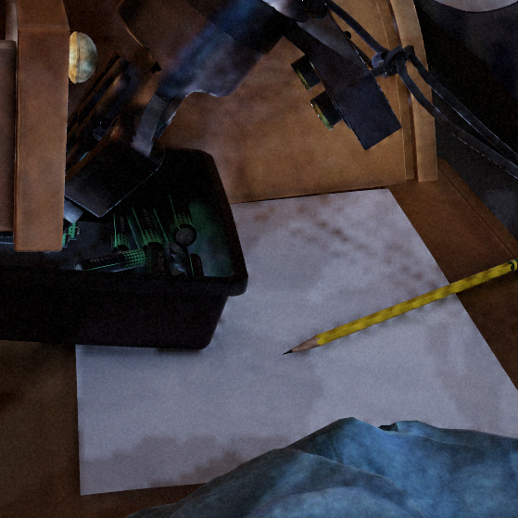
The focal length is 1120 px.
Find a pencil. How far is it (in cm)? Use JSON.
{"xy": [310, 344], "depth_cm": 58.3}
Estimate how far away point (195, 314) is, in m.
0.575
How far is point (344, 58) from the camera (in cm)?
54.5
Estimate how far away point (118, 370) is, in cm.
57.6
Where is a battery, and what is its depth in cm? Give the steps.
Pixel: (148, 230)
Edges: (132, 234), (154, 224)
Apparent span = √((154 − 132)² + (234 − 224)²) = 24 px
True span ≈ 1.5 cm
Depth = focal length × true span / apparent span = 1120 × 1.5 / 24 = 70.0 cm
